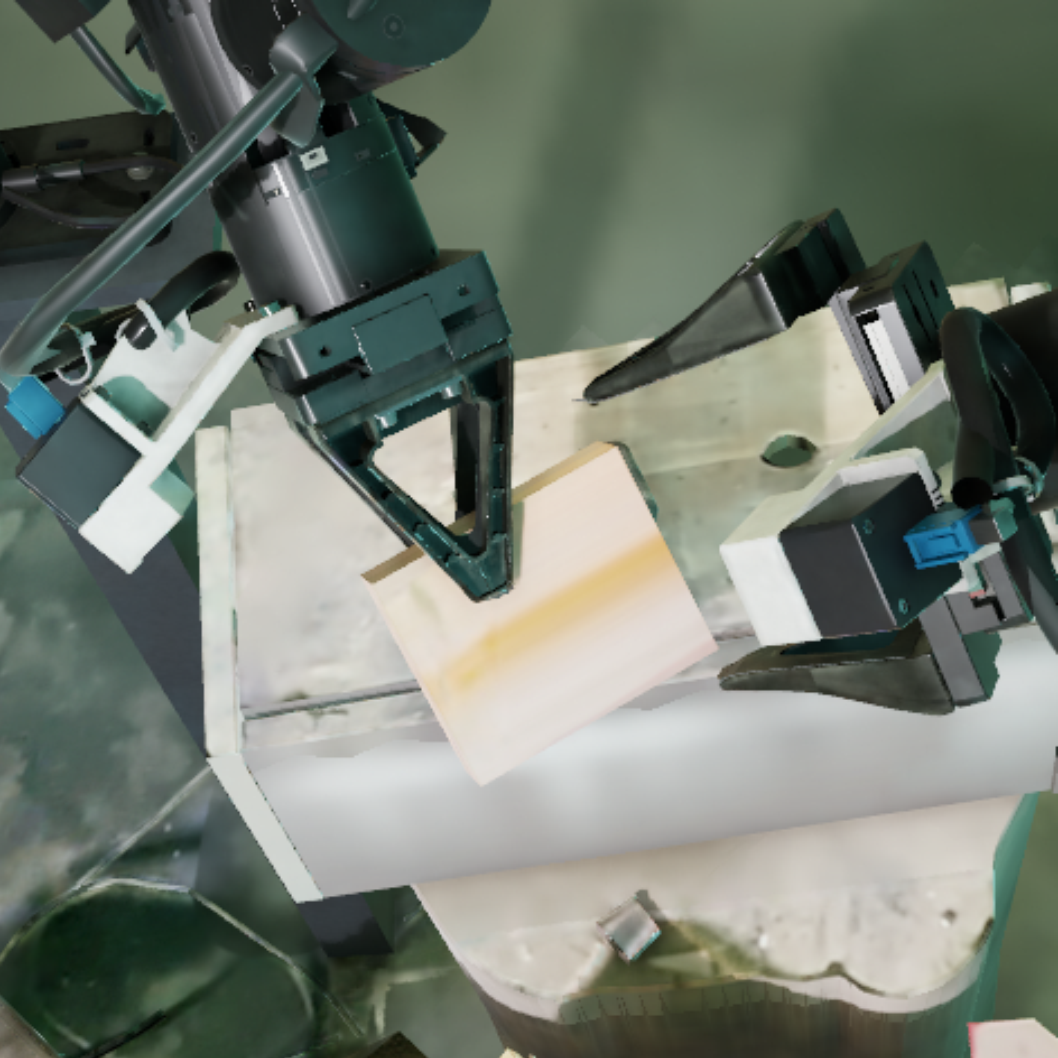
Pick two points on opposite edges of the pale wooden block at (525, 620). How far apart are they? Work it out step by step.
Physical size ≈ 8.7 cm
Edges: (419, 681), (664, 542)
Size in pixels = √((664 − 419)² + (681 − 542)²) = 282 px
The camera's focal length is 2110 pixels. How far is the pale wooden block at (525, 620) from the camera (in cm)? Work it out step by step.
Distance from the camera = focal length × physical size / size in pixels = 2110 × 8.7 / 282 = 65.1 cm
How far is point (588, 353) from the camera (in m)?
0.821
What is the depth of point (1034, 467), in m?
0.528
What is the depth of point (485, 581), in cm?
64.2
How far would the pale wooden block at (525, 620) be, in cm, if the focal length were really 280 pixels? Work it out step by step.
Distance from the camera = focal length × physical size / size in pixels = 280 × 8.7 / 282 = 8.6 cm
